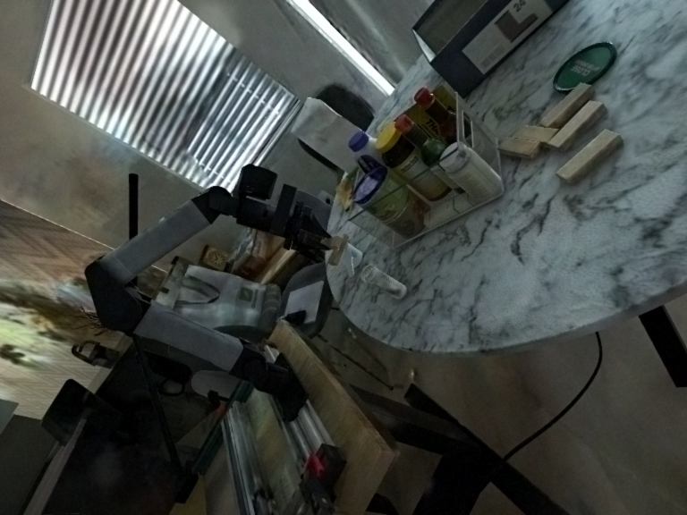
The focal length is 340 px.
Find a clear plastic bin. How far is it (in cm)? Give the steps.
Location: (421, 208)
Edge pixels: (382, 242), (490, 131)
Apparent size = sqrt((490 - 382)^2 + (242 - 131)^2) = 155 px
Actual size ≈ 27.6 cm
Depth = focal length * actual size / apparent size = 340 * 27.6 / 155 = 60.5 cm
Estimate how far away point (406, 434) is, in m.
0.88
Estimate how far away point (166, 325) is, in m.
0.64
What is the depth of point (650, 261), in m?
0.35
